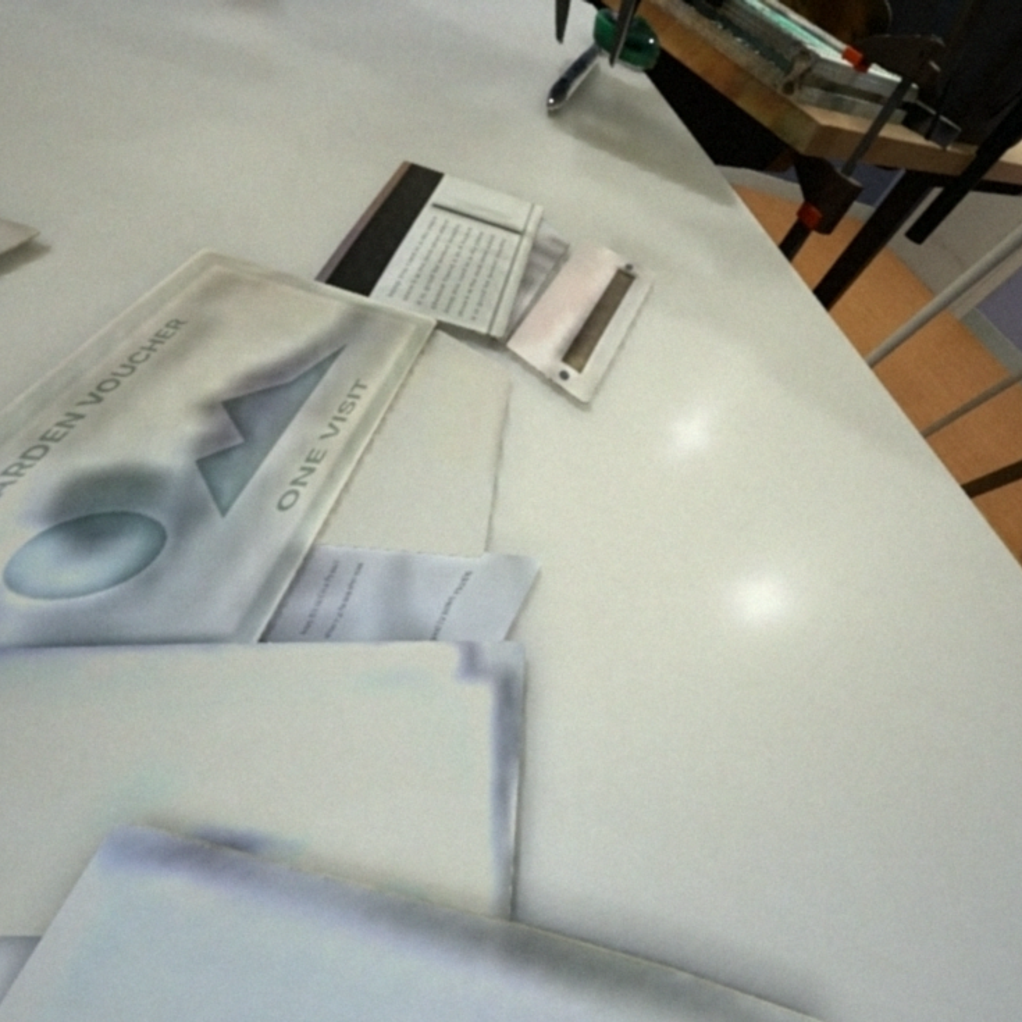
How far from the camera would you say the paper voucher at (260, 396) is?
83 millimeters.

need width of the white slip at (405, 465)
28 millimeters.

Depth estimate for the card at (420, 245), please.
124 millimeters.

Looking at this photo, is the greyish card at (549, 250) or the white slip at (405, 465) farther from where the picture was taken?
The greyish card.

